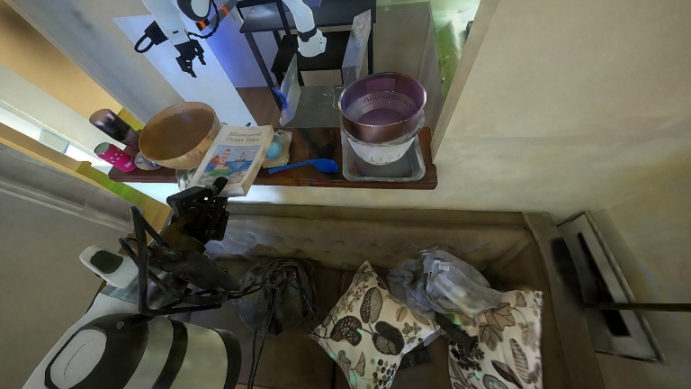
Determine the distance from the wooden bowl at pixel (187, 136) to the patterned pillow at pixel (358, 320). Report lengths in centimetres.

Around 102.5 cm, point to point.

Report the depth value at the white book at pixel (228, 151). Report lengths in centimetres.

Roughly 49.4 cm.

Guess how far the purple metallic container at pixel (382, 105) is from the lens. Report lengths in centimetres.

Depth: 74.5 cm.

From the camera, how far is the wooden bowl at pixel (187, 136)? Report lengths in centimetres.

About 90.3 cm.

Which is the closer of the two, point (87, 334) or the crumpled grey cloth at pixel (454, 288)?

Looks like point (87, 334).

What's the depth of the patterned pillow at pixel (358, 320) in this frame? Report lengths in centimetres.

Roughly 92.6 cm from the viewpoint.

